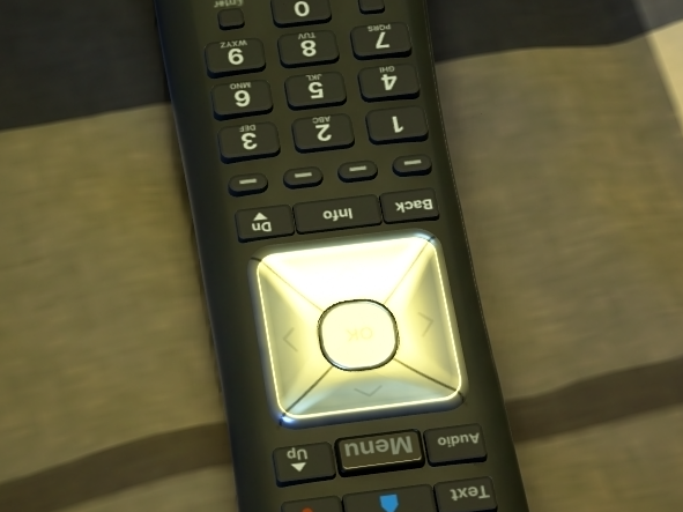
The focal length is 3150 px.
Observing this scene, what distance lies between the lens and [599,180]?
567 millimetres

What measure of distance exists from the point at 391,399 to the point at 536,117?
0.075 m

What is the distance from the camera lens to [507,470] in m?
0.519

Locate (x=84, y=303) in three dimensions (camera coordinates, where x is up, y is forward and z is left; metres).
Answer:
(-0.008, 0.547, 0.045)

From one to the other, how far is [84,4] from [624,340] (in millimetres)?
117

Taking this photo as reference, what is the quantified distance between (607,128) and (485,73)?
24mm

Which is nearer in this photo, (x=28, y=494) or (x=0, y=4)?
(x=28, y=494)

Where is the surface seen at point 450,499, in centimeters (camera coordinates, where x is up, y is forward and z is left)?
(-4.0, 51.3, -1.8)

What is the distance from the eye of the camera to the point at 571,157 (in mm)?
569

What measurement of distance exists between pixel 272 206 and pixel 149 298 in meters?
0.027

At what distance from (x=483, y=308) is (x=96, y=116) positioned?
79mm

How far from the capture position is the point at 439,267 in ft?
1.754

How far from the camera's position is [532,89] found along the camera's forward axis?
574mm

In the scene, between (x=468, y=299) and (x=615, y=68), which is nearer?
(x=468, y=299)

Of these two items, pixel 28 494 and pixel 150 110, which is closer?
pixel 28 494

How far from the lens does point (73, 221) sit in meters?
0.557

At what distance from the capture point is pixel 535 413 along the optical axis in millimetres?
540

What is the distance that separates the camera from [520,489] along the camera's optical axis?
519 millimetres

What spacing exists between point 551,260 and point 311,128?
0.161 ft

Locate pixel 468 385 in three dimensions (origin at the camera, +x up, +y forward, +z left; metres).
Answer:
(-0.022, 0.525, -0.021)

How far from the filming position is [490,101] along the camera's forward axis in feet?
1.880
